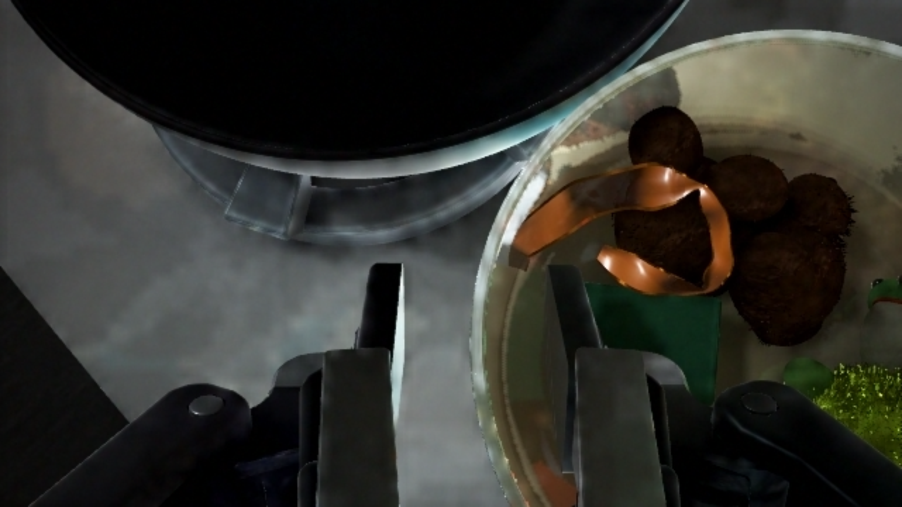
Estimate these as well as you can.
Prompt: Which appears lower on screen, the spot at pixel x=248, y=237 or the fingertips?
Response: the fingertips

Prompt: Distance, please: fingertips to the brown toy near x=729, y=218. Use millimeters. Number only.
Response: 62

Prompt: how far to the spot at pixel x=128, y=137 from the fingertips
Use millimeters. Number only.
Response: 148

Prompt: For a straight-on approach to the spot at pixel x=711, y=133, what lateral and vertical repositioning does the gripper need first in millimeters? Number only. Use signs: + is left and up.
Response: -59, 14

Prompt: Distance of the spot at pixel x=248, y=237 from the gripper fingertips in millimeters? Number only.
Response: 110

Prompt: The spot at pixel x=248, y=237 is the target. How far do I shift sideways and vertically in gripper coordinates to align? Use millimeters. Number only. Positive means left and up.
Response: 64, -28

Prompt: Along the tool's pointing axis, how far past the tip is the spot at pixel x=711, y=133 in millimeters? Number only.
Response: 59

